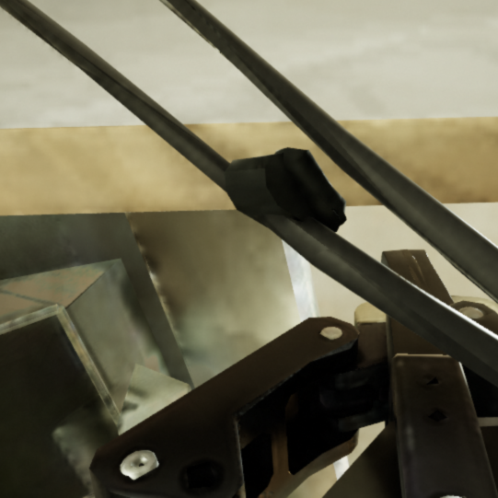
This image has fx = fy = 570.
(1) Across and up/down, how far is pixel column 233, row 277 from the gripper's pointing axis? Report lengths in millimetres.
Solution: left by 78 mm; down by 135 mm
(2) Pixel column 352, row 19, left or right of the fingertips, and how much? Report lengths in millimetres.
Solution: left by 14 mm
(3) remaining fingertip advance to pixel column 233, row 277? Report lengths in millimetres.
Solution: roughly 286 mm
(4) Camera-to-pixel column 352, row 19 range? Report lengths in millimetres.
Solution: roughly 176 mm
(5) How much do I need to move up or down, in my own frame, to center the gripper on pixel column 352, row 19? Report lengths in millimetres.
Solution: up by 71 mm
